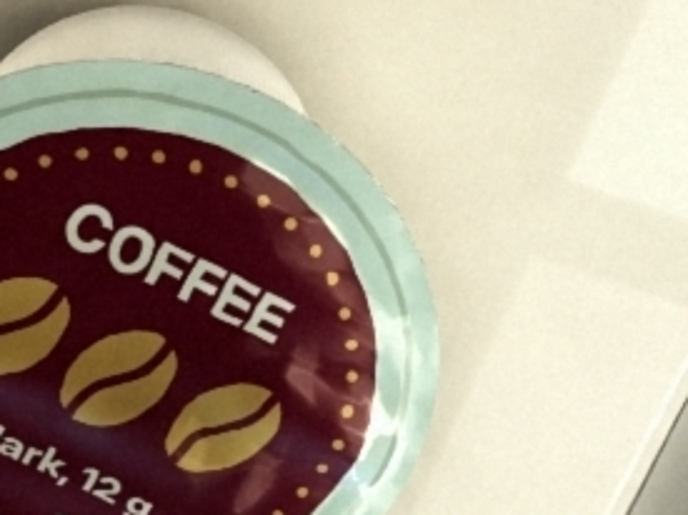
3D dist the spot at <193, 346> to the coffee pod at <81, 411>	0.4in
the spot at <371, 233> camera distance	5.3in
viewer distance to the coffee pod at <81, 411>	5.5in
